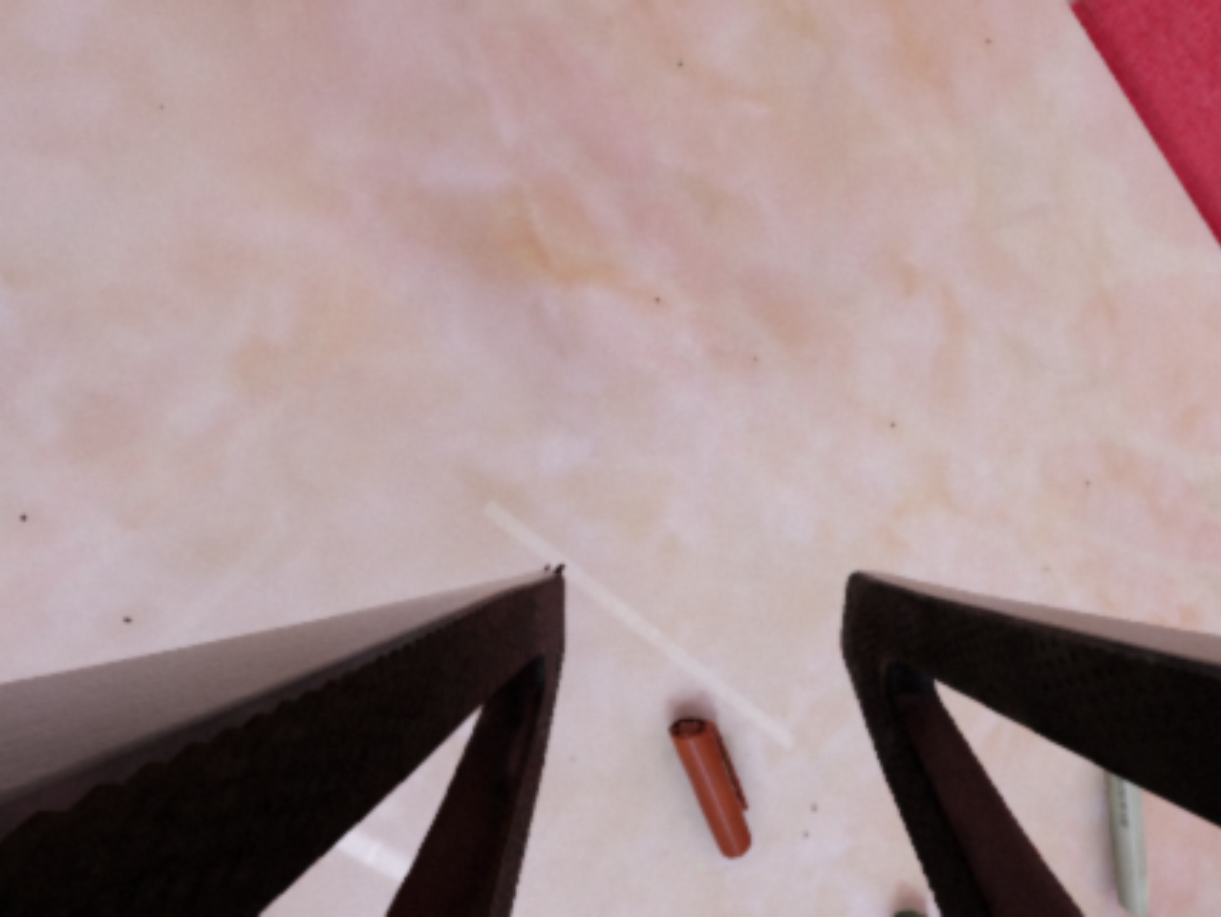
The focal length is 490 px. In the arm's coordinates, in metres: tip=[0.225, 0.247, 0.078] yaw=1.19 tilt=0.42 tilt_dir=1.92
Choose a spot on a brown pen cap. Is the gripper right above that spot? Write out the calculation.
Brown pen cap: pixel (703, 740)
Going straight down, the gripper lands at: (598, 538)
Offset right in the image ≈ 0.028 m
Offset up in the image ≈ -0.058 m
Image right, in the arm's axes = (cos(yaw), sin(yaw)) = (cos(1.19), sin(1.19)) = (0.372, 0.928)
Image up, in the arm's axes = (-sin(yaw), cos(yaw)) = (-0.928, 0.372)
Move = offset right * image right + offset up * image up = 0.028 * (0.372, 0.928) + (-0.058) * (-0.928, 0.372) = (0.064, 0.004) m
Goal = tip + move = (0.225, 0.247) + (0.064, 0.004) = (0.289, 0.251) m
Length of the move = sqrt(0.064^2 + 0.004^2) = 0.064 m
Lined up (within 0.02 m)? 0.064 >= 0.02, so no
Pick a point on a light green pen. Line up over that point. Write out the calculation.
Light green pen: pixel (1122, 815)
Going straight down, the gripper lands at: (598, 538)
Offset right in the image ≈ 0.220 m
Offset up in the image ≈ -0.122 m
Image right, in the arm's axes = (cos(yaw), sin(yaw)) = (cos(1.19), sin(1.19)) = (0.372, 0.928)
Image up, in the arm's axes = (-sin(yaw), cos(yaw)) = (-0.928, 0.372)
Move = offset right * image right + offset up * image up = 0.220 * (0.372, 0.928) + (-0.122) * (-0.928, 0.372) = (0.195, 0.159) m
Goal = tip + move = (0.225, 0.247) + (0.195, 0.159) = (0.420, 0.406) m
Length of the move = sqrt(0.195^2 + 0.159^2) = 0.252 m
Lined up before moving (within 0.02 m)? 0.252 >= 0.02, so no
